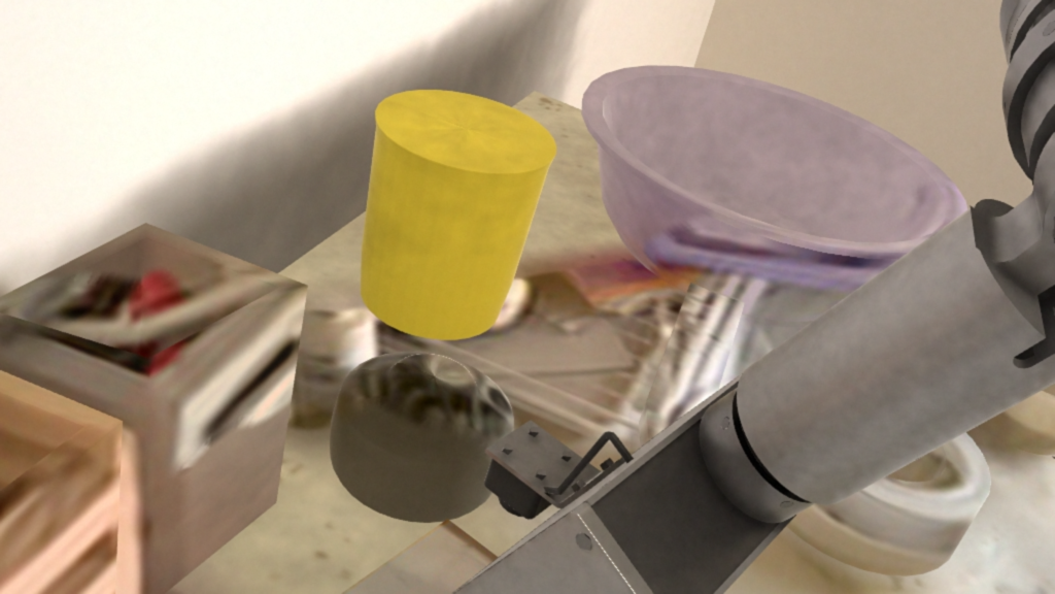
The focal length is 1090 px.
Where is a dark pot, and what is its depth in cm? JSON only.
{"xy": [420, 451], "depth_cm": 51.0}
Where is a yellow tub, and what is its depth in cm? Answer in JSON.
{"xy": [461, 200], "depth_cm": 60.5}
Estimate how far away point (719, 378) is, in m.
0.669
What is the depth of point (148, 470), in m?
0.410
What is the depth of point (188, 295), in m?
0.466
